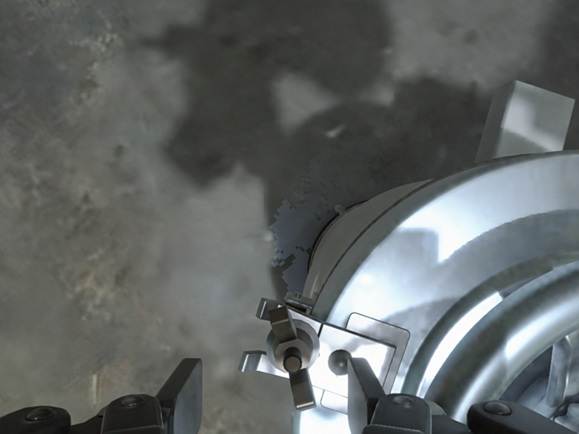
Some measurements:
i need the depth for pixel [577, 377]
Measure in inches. Approx. 5.6in.
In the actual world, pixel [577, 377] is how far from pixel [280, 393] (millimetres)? Approx. 503mm.
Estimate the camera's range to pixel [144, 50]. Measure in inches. Approx. 23.3in.
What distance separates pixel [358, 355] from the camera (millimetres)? Approx. 166mm.
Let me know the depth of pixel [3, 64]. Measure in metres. Approx. 0.596m.
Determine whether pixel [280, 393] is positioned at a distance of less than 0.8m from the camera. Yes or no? Yes.
